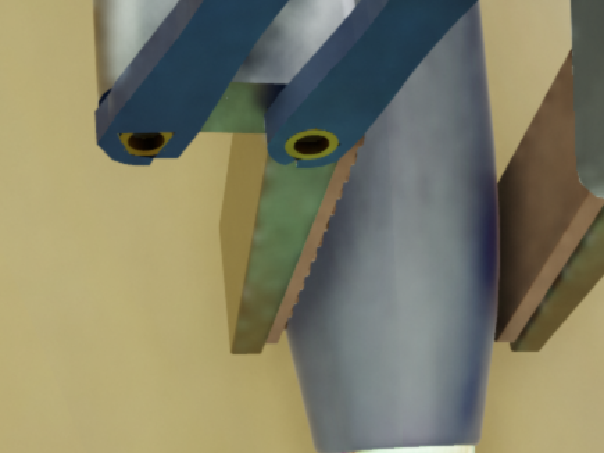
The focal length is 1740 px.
How far off is point [561, 171] from whoever took this picture, in inches? Use a full sentence.
In this image, the depth of point [561, 171] is roughly 9.1 in.
camera distance: point [154, 380] less than point [579, 88]? Return a boolean.
false
Checking: how far is point [561, 171] from point [451, 81], in inches? Use a full sentence.
Between point [561, 171] and point [451, 81], the distance is 1.0 in.
Would you say point [451, 81] lies more than 4 in from where the camera is? Return a boolean.
true
Using depth, how far is point [410, 243] from point [38, 413], in inches? Use a full sentence.
In the real scene, point [410, 243] and point [38, 413] are separated by 3.4 in, point to point.
So how far away from us is point [220, 316] in this picture, in inches? Use a full sentence.
Point [220, 316] has a depth from the camera of 11.8 in.
